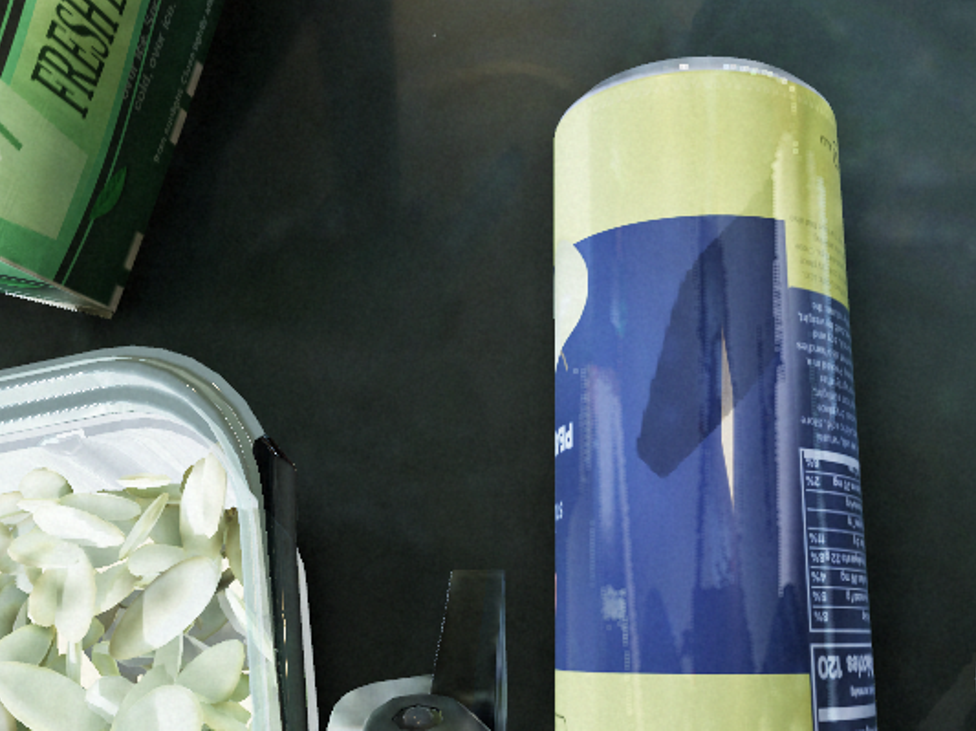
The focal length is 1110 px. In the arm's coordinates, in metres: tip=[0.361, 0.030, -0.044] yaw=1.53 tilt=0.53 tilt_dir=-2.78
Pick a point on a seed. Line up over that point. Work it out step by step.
Seed: at (184, 589)
Where the gripper would land: (737, 607)
Error right in the image ~ -0.109 m
Error up in the image ~ 0.007 m
Image right, in the arm's axes = (cos(yaw), sin(yaw)) = (cos(1.53), sin(1.53)) = (0.041, 0.999)
Image up, in the arm's axes = (-sin(yaw), cos(yaw)) = (-0.999, 0.041)
Move = error right * image right + error up * image up = -0.109 * (0.041, 0.999) + 0.007 * (-0.999, 0.041) = (-0.011, -0.109) m
Target = tip + move = (0.361, 0.030) + (-0.011, -0.109) = (0.350, -0.079) m
Distance to move = sqrt((-0.011)**2 + (-0.109)**2) = 0.110 m
Already lined up (within 0.02 m)? 0.110 >= 0.02, so no
